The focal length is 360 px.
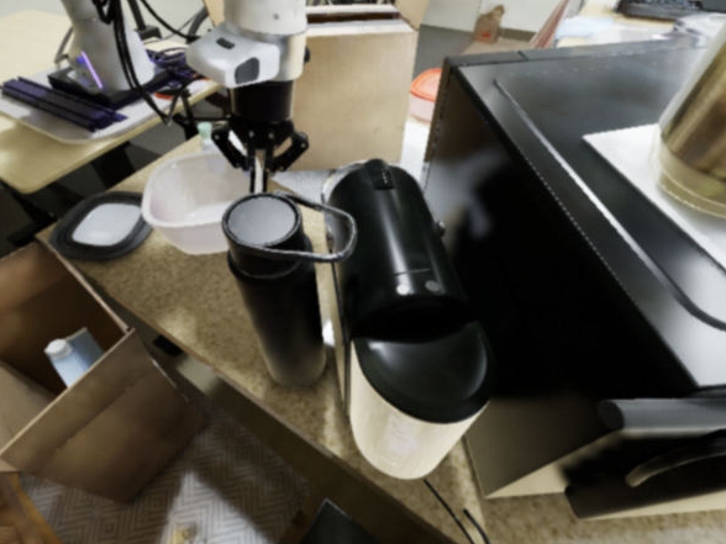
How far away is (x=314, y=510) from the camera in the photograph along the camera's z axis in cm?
107.9

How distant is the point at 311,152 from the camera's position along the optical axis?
0.68 metres

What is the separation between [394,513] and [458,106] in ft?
3.73

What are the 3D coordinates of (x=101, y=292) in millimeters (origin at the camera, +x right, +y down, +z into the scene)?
(-1186, 94, 1505)

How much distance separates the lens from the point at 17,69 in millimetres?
944

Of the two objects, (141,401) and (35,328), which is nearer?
(141,401)

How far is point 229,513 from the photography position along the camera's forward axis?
53.9 centimetres

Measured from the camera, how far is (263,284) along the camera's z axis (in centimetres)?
27.9

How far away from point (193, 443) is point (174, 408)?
0.12 m

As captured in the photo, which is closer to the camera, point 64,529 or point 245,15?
point 245,15

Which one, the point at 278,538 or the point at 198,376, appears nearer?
the point at 278,538

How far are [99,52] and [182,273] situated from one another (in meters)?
0.59

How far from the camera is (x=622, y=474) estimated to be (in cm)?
27.8

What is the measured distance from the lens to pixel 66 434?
0.37 m

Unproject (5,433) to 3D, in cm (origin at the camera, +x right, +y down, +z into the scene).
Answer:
(-40.7, 18.4, 37.1)

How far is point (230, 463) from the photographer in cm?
58.0

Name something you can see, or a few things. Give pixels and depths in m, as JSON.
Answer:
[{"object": "black coffee machine", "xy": [378, 289], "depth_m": 0.268}, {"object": "open box", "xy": [16, 407], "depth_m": 0.432}]

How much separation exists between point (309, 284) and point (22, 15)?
6.386 feet
